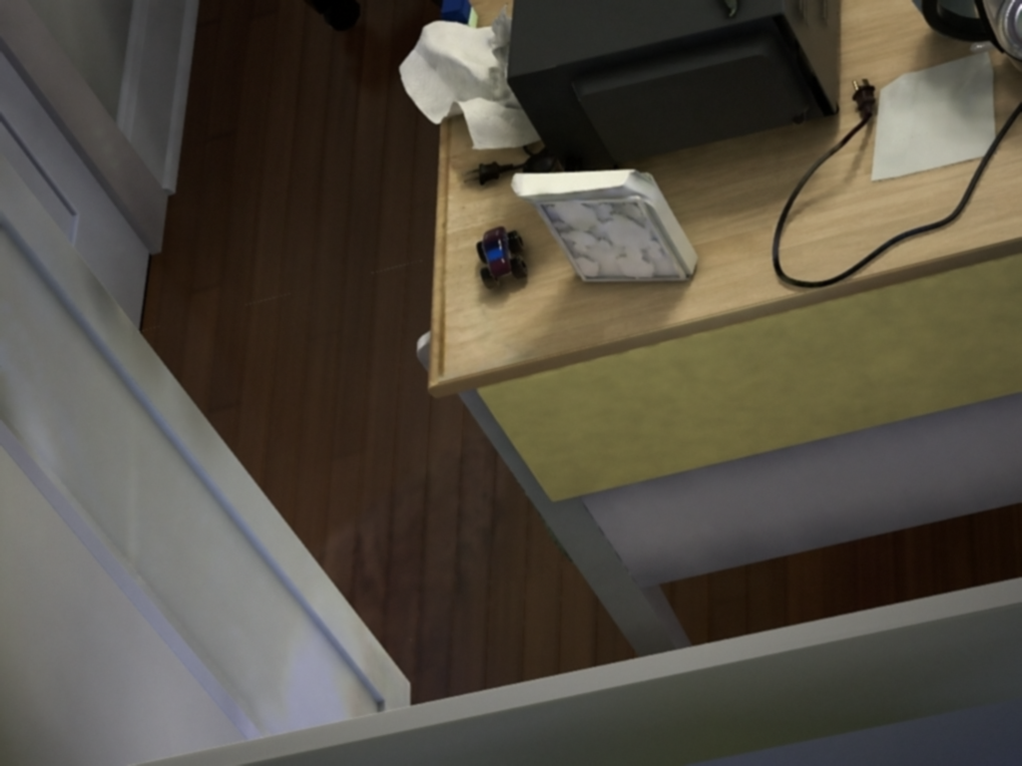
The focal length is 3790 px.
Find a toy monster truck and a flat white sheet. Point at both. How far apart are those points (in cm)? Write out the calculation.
Toy monster truck: at (489, 253), depth ≈ 460.5 cm
Flat white sheet: at (961, 121), depth ≈ 448.4 cm
Difference in the image plane ≈ 58.0 cm
Depth difference = 460.5 − 448.4 = 12.1 cm
Distance = √(difference in the image plane² + depth difference²) = √(58.0² + 12.1²) = 59.2 cm
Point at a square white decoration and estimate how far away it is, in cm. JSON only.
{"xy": [608, 248], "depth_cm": 450.1}
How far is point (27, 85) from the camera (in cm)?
598.5
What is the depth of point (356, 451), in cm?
582.9
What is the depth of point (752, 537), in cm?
482.9
